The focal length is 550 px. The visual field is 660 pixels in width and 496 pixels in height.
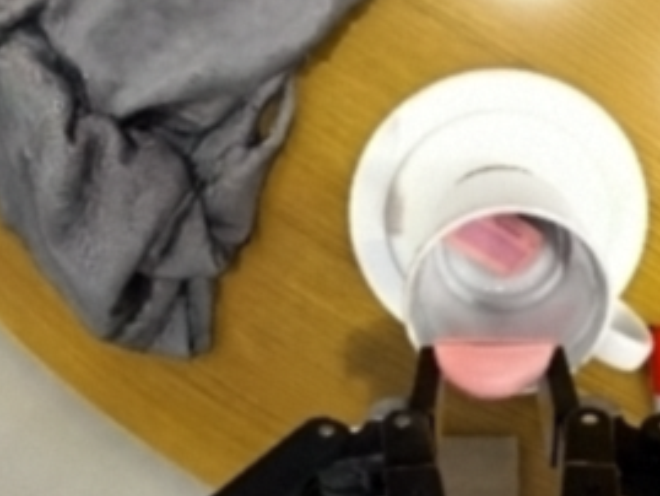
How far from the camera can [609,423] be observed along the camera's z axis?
0.118m

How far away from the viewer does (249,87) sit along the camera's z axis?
31.0 cm

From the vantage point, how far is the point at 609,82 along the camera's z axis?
0.283 metres

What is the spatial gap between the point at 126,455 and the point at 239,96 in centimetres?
38.2

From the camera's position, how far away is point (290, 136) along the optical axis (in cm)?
34.8

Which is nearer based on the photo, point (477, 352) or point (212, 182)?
point (477, 352)

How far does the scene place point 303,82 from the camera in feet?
1.098

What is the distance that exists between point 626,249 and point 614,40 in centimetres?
13.1

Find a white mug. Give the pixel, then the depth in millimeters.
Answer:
[582,315], 233 millimeters

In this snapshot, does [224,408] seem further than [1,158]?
Yes

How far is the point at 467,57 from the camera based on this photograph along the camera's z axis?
0.302 metres

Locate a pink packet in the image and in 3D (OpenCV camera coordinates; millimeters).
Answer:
(489, 376), at (43, 37, 148)

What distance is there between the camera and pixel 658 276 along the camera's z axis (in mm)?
312

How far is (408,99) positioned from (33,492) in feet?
1.492

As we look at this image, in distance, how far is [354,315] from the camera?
377 millimetres

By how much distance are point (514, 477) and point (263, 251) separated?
0.246 meters

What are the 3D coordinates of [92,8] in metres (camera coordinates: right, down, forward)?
(-0.141, -0.125, 0.273)

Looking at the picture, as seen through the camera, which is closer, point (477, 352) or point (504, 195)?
point (477, 352)

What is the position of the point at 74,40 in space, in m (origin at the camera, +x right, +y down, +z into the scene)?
(-0.154, -0.111, 0.285)
